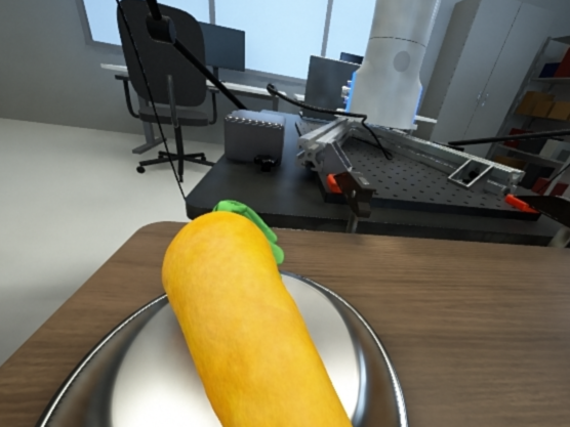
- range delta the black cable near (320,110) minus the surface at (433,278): 67mm
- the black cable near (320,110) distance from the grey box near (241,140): 146mm
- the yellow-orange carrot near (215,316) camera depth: 69mm
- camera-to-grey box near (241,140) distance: 350mm
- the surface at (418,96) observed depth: 459mm
